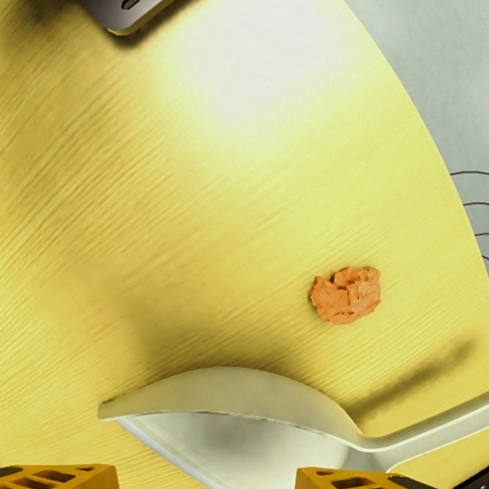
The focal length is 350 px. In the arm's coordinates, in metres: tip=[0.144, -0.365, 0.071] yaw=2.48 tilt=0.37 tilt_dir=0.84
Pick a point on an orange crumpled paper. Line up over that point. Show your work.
Orange crumpled paper: at (360, 293)
Spot straight below the gripper: (220, 318)
Gap right in the picture ≈ 0.073 m
Gap up in the picture ≈ 0.033 m
Picture right, in the arm's axes = (cos(yaw), sin(yaw)) = (cos(2.48), sin(2.48)) = (-0.789, 0.614)
Picture up, in the arm's axes = (-sin(yaw), cos(yaw)) = (-0.614, -0.789)
Move = gap right × picture right + gap up × picture up = 0.073 × (-0.789, 0.614) + 0.033 × (-0.614, -0.789) = (-0.078, 0.019) m
New position = tip + move = (0.144, -0.365) + (-0.078, 0.019) = (0.066, -0.346) m
Length of the move = √((-0.078)² + 0.019²) = 0.080 m
Lined up before the move (within 0.02 m)? 0.080 ≥ 0.02, so no
